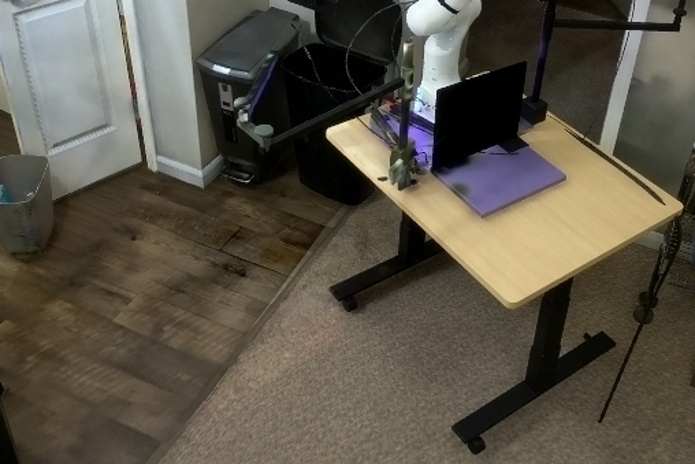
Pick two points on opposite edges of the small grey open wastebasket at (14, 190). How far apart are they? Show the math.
True span ≈ 38.5 cm
Edges: (11, 154), (20, 258)
Apparent span = √((20 - 11)² + (258 - 154)²) = 104 px
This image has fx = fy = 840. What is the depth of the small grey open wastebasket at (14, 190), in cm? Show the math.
Depth = focal length · true span / apparent span = 840 · 38.5 / 104 = 311.0 cm
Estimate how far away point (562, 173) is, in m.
2.524
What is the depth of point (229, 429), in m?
2.595
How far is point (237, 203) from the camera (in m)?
3.460
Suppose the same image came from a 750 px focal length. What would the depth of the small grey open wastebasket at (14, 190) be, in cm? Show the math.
Depth = focal length · true span / apparent span = 750 · 38.5 / 104 = 277.6 cm
